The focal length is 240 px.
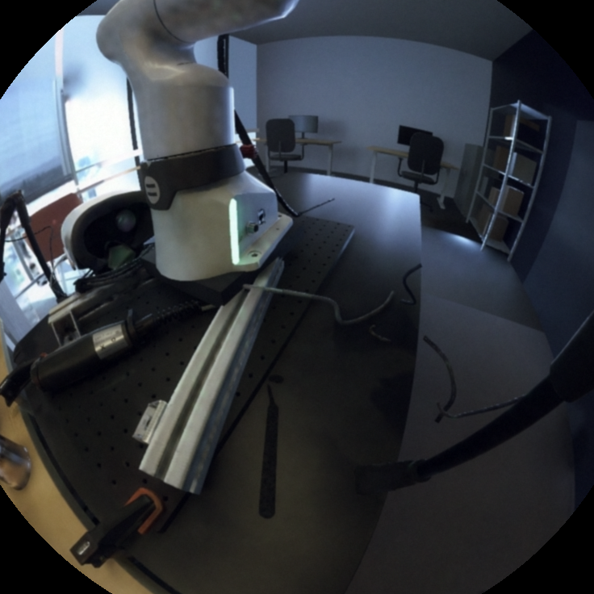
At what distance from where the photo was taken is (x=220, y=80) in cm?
16.4

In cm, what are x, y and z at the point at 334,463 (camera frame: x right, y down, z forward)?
(3.4, 15.0, 18.2)

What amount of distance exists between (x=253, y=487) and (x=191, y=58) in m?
0.455

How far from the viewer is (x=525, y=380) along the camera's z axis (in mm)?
989

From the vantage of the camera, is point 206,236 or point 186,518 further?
point 206,236

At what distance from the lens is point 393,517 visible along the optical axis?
1.982ft

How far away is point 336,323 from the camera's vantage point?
1.043ft

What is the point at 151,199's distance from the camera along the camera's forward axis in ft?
0.708

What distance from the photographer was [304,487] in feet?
0.542

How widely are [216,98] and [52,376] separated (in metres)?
0.354

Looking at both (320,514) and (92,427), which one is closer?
(320,514)

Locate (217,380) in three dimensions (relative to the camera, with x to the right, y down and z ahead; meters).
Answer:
(-0.068, 0.071, 0.192)

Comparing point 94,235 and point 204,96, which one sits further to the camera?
point 94,235

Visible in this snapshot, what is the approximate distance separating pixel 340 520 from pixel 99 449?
9.24 inches

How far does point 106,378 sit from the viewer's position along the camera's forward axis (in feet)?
0.708

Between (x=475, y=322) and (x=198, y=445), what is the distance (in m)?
1.830

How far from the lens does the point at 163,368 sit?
0.238 meters
